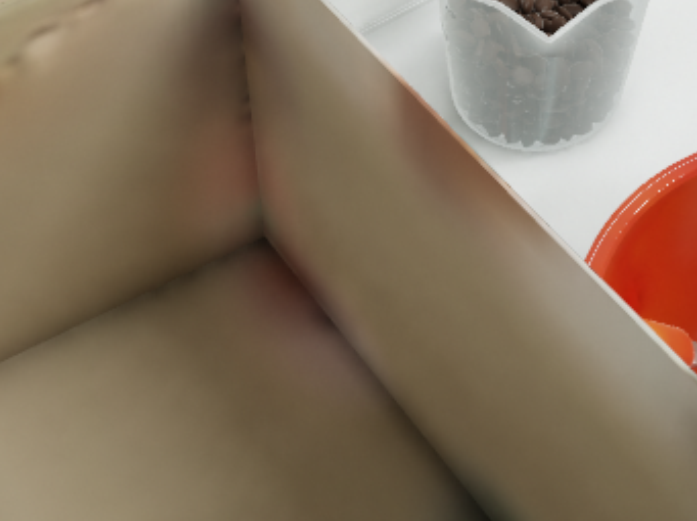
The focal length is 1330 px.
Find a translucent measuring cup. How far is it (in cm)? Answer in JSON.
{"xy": [542, 82], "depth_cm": 47.8}
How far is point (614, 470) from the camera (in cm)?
32.7
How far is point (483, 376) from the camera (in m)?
0.37
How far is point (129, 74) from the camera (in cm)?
40.1
